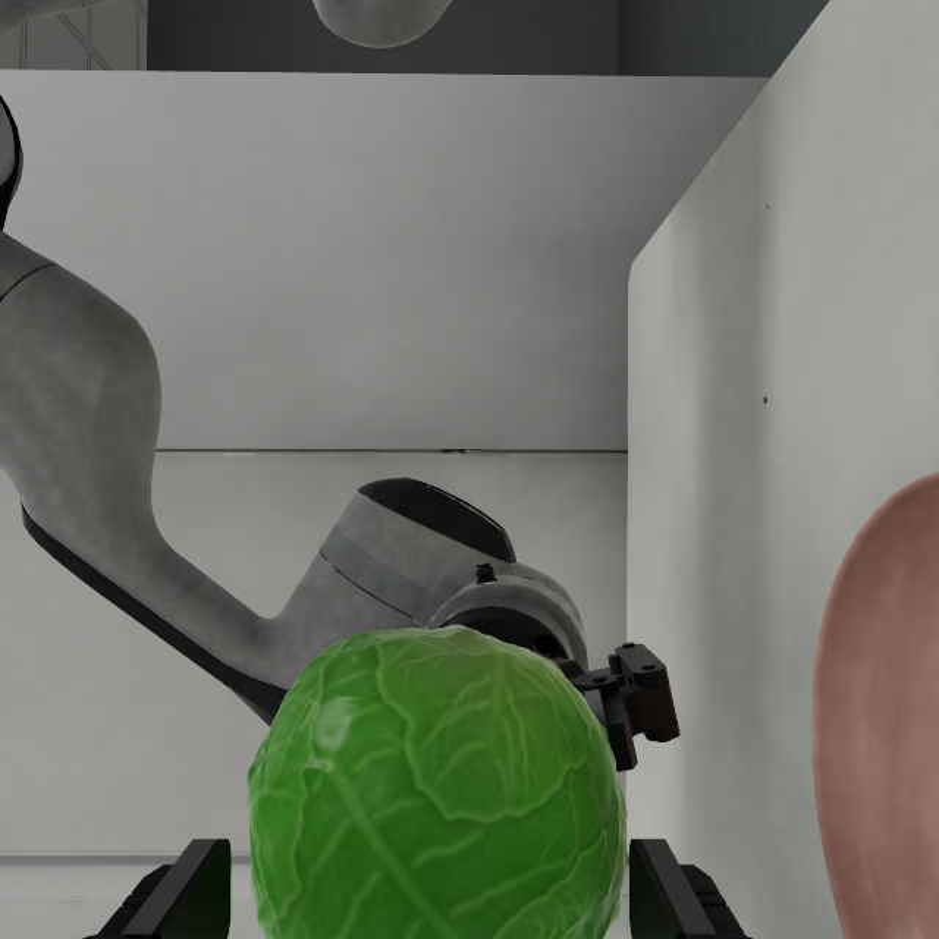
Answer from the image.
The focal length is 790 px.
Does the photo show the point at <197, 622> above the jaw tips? Yes.
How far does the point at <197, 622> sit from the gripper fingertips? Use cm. My estimate: 32.8 cm.
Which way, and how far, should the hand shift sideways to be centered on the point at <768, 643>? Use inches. Should be 6.8 in right.
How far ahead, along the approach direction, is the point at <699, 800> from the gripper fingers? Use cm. Roughly 39.0 cm.
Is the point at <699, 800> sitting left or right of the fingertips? My answer: right.
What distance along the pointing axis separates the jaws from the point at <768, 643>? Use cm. The point at <768, 643>: 26.4 cm.
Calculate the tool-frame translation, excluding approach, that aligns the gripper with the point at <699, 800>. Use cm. Move 17.1 cm right and 14.5 cm down.
